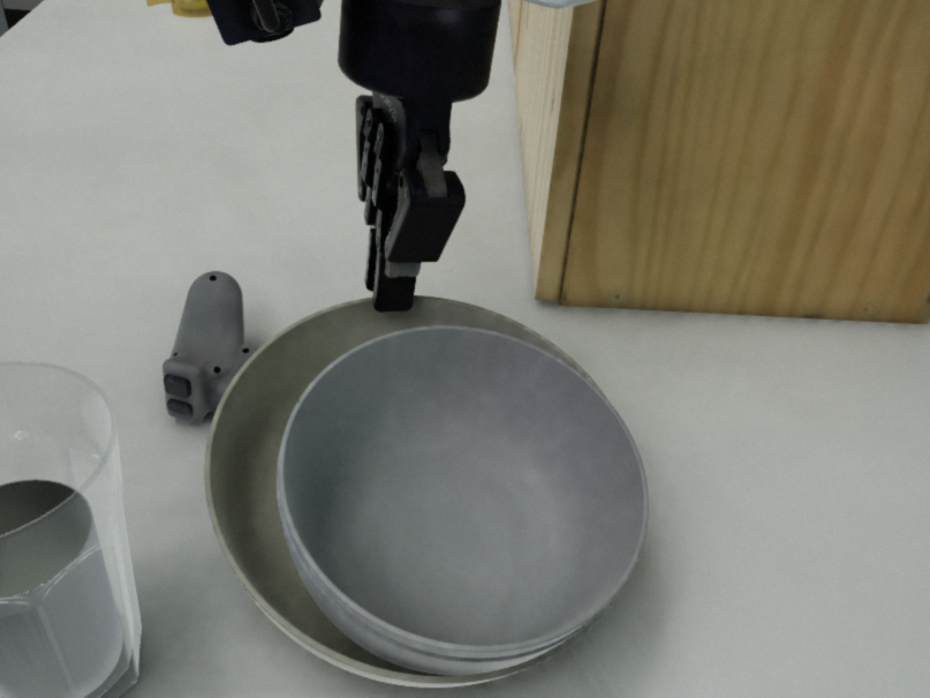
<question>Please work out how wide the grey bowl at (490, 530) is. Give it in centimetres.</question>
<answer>17.1 cm</answer>
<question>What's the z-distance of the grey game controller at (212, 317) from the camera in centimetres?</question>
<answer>55.5 cm</answer>
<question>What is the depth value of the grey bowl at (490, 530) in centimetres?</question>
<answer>46.6 cm</answer>
